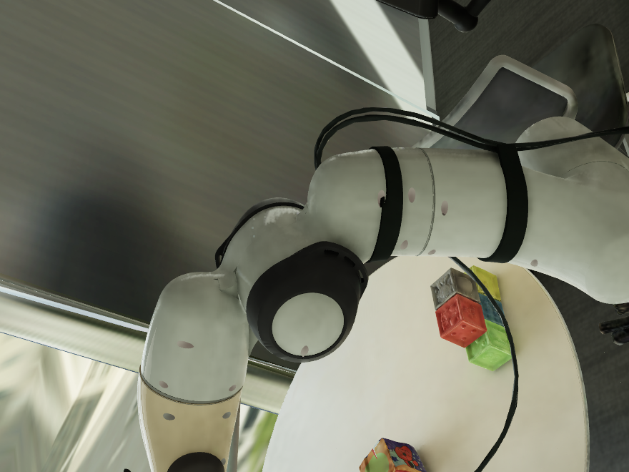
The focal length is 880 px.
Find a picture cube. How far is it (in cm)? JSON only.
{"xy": [392, 464], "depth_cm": 145.2}
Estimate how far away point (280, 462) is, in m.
1.91
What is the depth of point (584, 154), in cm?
91.6
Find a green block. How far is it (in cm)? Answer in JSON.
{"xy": [494, 350], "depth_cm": 140.3}
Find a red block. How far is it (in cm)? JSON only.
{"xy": [459, 310], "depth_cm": 138.9}
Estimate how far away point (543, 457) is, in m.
1.29
